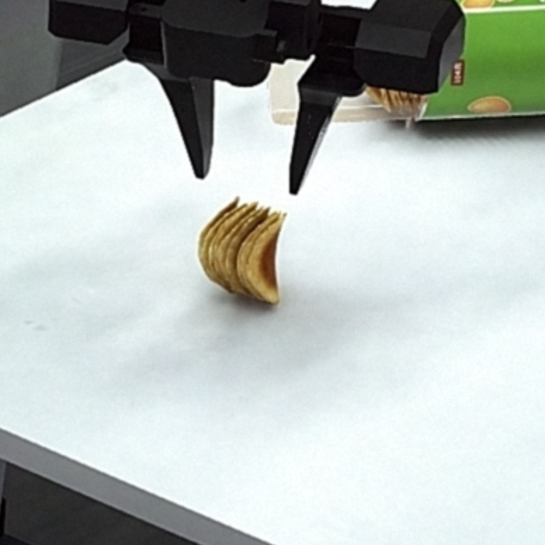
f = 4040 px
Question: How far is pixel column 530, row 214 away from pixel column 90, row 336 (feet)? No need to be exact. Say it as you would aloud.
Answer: One foot.

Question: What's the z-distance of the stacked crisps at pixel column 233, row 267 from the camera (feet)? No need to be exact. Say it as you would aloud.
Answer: Six feet.

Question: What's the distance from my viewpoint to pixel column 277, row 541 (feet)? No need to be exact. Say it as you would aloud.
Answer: Six feet.

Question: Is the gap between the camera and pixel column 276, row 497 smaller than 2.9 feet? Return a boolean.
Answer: False

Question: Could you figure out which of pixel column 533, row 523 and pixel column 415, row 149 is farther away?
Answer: Pixel column 415, row 149.

